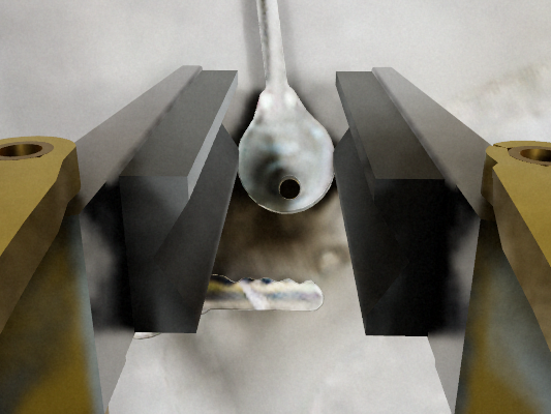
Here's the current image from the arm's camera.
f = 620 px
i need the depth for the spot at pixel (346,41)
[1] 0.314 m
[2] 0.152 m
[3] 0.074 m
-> 2
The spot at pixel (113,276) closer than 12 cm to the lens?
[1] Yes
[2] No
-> 1
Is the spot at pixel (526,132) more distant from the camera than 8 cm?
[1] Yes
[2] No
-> 1
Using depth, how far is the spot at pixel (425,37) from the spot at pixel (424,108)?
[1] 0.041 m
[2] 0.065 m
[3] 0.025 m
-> 2
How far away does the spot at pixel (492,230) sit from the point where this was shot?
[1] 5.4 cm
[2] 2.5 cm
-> 1
